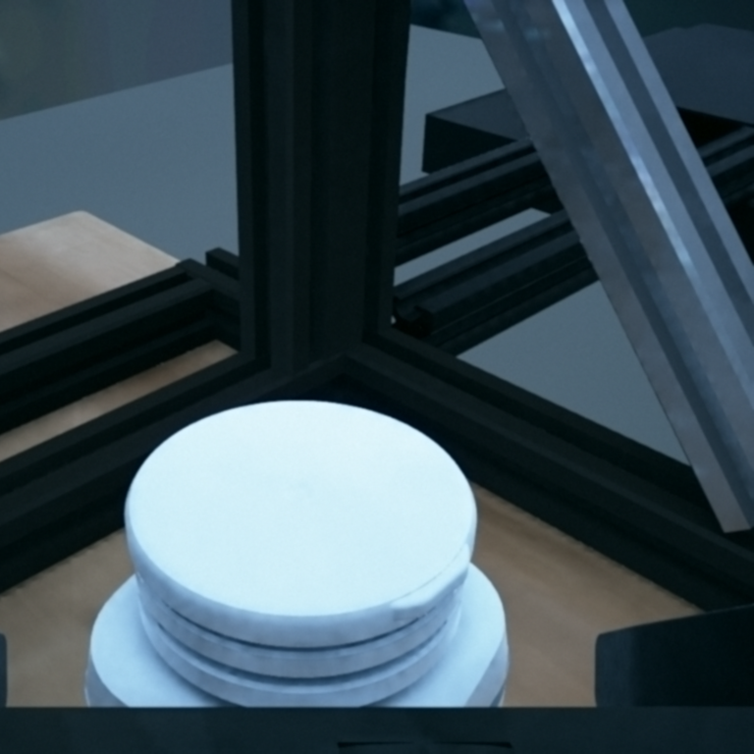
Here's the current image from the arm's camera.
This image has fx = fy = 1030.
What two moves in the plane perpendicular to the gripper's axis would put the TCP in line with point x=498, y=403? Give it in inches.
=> 2.2 in right / 1.1 in up
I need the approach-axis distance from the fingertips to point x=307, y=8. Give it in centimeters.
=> 8.3 cm
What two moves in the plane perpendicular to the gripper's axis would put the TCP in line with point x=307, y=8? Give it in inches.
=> 0.2 in right / 4.5 in up
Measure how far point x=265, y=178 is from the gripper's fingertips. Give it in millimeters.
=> 139 mm
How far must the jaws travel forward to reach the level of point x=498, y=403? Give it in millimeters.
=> 118 mm
